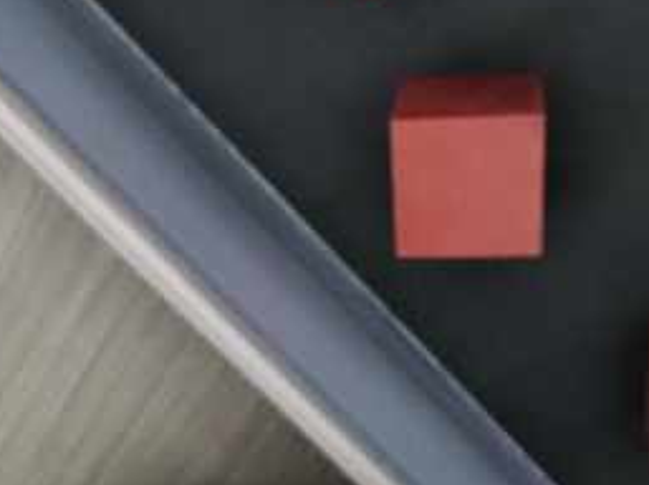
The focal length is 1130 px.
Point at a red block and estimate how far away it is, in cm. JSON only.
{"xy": [481, 210], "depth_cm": 14.9}
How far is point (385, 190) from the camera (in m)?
0.17
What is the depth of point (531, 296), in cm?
17.5
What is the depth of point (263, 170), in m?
0.17
